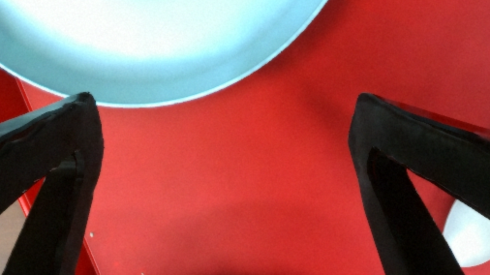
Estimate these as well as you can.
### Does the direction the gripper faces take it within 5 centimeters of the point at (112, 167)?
No.

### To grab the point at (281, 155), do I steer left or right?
Right.

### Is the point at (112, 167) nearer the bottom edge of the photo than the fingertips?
Yes.

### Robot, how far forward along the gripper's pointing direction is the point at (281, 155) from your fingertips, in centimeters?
Around 6.7 centimeters.

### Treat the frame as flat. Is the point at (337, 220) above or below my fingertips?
Below.

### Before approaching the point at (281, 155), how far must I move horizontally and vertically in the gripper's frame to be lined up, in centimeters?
Right by 3.4 centimeters / down by 7.0 centimeters.

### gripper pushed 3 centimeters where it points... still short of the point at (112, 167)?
Yes.

